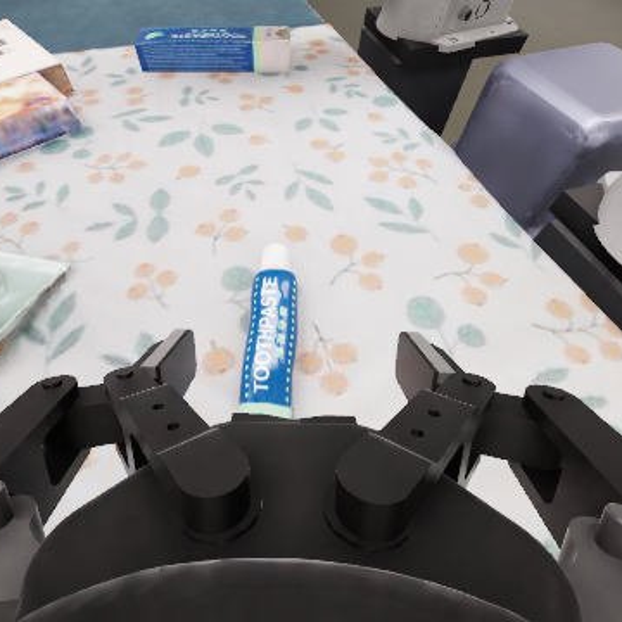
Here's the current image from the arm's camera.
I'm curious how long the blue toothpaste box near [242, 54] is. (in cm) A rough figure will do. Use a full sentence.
The actual length of the blue toothpaste box near [242, 54] is close to 22 cm.
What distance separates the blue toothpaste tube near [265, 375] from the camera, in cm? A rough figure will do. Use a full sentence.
The camera is separated from the blue toothpaste tube near [265, 375] by 23 cm.
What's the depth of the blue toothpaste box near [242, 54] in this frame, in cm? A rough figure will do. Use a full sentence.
Looking through the camera, the blue toothpaste box near [242, 54] is about 50 cm away.
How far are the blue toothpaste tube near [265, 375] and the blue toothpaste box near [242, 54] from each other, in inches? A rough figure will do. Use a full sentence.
The direct distance between the blue toothpaste tube near [265, 375] and the blue toothpaste box near [242, 54] works out to 19 in.
